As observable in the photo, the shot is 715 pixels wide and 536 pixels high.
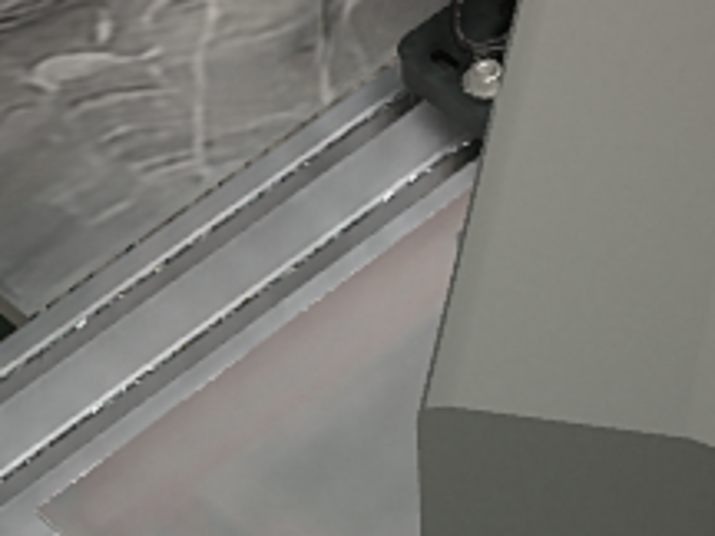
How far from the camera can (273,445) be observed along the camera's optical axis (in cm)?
110.8

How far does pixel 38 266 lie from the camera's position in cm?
116.6

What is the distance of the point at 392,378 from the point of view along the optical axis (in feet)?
3.69

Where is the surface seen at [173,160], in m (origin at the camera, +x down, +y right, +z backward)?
(-0.035, -0.059, -1.194)

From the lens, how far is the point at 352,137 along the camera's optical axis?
120.2 cm

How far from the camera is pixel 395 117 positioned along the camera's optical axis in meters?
1.21

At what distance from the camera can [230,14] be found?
1236mm

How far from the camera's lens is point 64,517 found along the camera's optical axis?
109.3 cm

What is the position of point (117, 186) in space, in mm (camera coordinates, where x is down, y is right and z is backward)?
(-26, -77, -1187)

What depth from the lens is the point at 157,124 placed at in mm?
1204

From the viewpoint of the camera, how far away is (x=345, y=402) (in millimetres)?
1118
